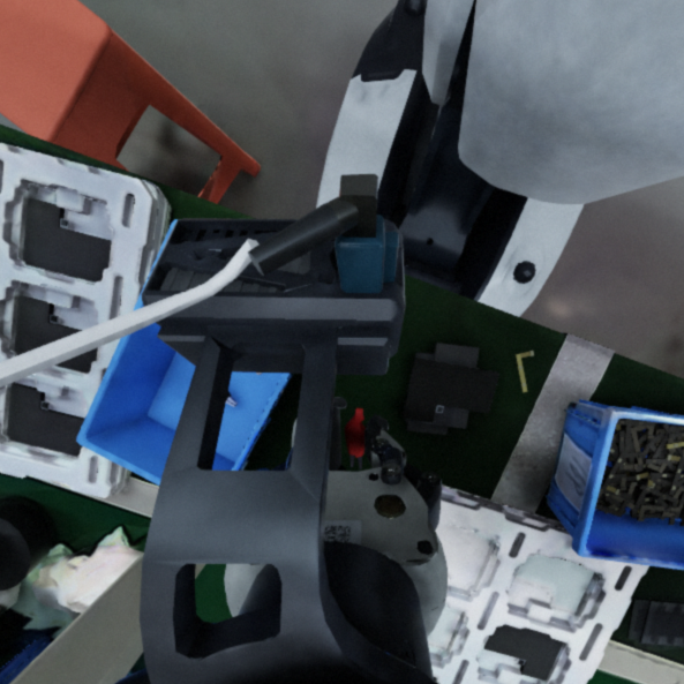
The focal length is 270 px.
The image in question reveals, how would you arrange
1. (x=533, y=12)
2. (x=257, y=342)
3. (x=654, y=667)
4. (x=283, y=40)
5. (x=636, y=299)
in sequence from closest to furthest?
(x=257, y=342) < (x=533, y=12) < (x=654, y=667) < (x=636, y=299) < (x=283, y=40)

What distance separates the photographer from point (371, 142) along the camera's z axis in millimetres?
620

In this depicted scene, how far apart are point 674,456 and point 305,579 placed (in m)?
0.379

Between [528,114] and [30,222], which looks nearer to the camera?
[528,114]

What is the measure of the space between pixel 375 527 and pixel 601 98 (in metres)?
0.213

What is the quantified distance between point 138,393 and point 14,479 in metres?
0.204

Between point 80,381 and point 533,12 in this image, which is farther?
point 80,381

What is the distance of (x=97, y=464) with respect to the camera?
0.308 meters

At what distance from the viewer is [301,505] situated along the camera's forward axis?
0.052 meters

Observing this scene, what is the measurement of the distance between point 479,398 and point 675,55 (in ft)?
0.731

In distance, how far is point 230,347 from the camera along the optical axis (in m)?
0.072

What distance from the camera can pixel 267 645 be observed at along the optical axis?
0.048m

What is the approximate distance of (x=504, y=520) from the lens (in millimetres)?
250

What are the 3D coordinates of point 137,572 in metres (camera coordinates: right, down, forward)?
(-0.157, 0.185, 0.222)

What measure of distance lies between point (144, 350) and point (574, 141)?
346 mm

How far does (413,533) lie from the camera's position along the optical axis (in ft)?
0.293

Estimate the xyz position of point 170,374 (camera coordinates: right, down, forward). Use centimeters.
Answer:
(-17.1, 3.8, 30.2)

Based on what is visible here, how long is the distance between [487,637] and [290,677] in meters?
0.387

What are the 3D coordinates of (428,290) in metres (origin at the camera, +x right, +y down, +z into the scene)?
(0.089, -0.047, 0.265)

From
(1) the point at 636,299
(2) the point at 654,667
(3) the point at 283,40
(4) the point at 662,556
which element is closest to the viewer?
(4) the point at 662,556

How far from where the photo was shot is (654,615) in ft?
0.795

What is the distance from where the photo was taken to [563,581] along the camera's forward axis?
25.6cm

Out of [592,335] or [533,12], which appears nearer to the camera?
[533,12]
